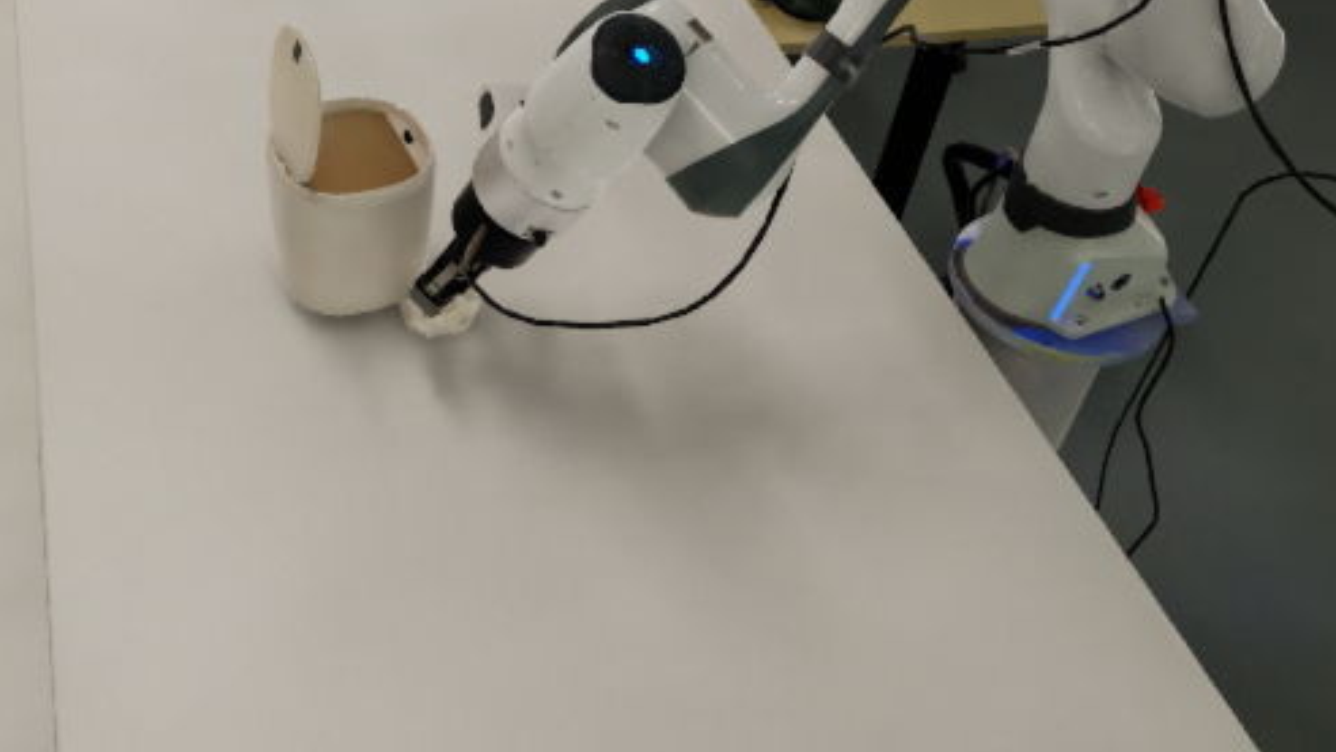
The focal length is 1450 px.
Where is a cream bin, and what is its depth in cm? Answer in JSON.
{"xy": [362, 172], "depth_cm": 129.1}
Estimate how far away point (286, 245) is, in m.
1.197
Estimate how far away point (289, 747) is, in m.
0.951
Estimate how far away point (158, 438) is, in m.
1.126
